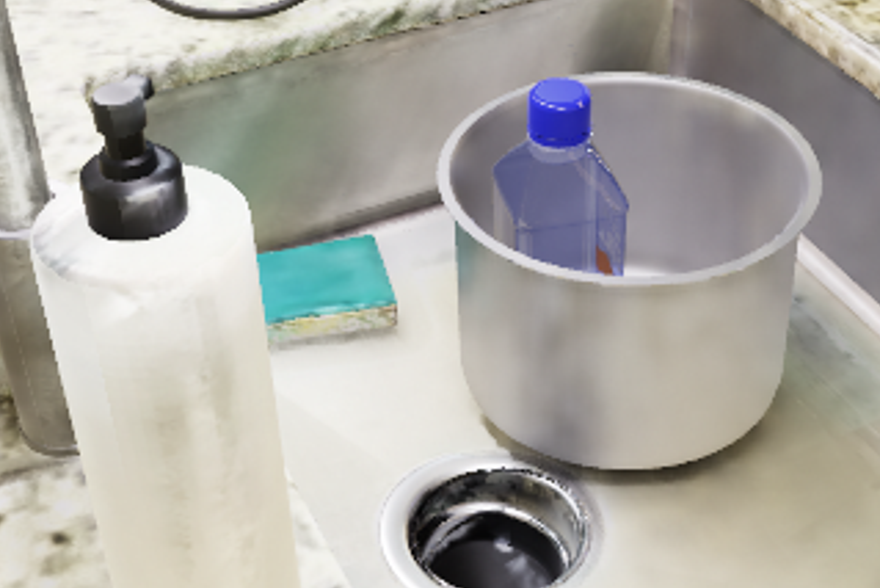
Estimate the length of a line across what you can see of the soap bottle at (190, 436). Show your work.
Real span ≈ 5.8 cm
Edge pixels: (80, 454), (278, 422)
Span in the image = √((278 - 80)² + (454 - 422)²) = 201 px
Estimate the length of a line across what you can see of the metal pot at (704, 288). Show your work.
Real span ≈ 22.4 cm
Edge pixels: (628, 72), (628, 469)
Span in the image = 469 - 72 = 397 px
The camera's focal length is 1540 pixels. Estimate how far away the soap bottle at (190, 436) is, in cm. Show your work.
Distance = focal length × real span / span in the image = 1540 × 5.8 / 201 = 44.4 cm
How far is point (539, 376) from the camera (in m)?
0.772
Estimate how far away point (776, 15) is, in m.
0.914
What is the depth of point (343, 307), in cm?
88.7
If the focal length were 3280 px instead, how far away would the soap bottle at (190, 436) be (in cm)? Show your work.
Distance = focal length × real span / span in the image = 3280 × 5.8 / 201 = 94.6 cm
